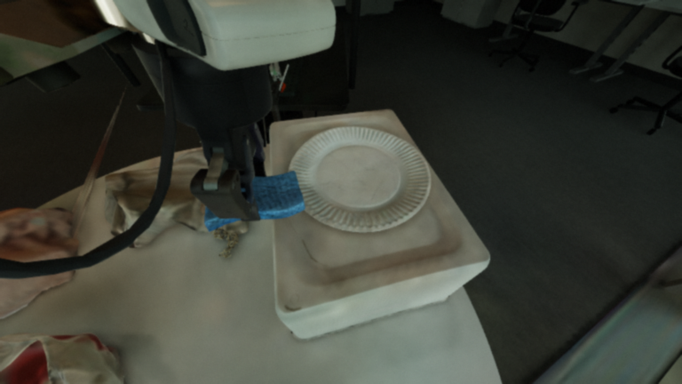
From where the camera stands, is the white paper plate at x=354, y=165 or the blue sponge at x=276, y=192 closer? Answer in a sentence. It looks like the blue sponge is nearer.
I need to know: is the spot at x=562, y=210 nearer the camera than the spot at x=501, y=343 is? No.
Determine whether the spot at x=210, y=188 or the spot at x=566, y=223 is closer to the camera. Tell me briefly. The spot at x=210, y=188, it seems.
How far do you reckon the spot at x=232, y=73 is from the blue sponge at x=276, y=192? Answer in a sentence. I get 149 millimeters.
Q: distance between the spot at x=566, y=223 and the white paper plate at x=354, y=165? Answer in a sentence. It comes to 1753 millimeters.
